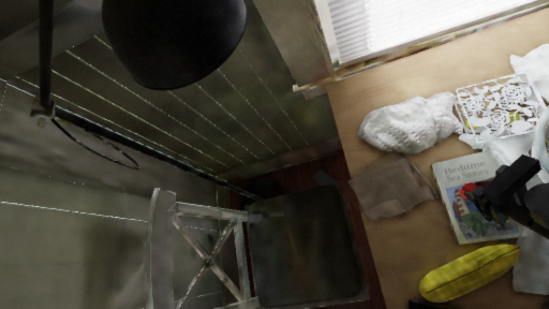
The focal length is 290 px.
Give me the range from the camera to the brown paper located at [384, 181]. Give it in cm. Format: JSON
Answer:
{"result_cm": 77.0}
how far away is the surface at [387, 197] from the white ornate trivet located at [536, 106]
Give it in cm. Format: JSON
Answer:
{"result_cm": 39.7}
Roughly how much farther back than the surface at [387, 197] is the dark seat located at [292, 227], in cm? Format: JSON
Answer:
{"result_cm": 32.0}
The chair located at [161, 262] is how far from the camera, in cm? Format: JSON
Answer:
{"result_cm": 79.4}
